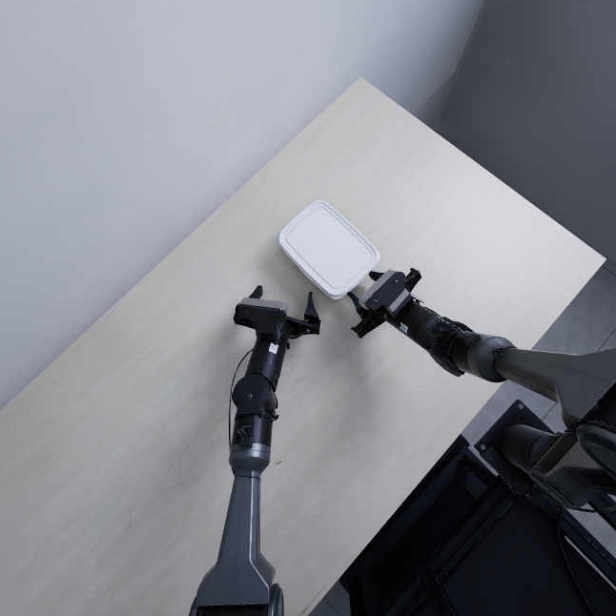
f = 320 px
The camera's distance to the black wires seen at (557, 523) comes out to 54.5 cm.
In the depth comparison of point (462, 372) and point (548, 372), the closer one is point (548, 372).
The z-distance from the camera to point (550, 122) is 112.7 cm.
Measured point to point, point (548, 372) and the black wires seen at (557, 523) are 45.9 cm apart.
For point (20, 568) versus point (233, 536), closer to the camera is point (233, 536).
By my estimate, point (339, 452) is 61.5 cm from the camera.
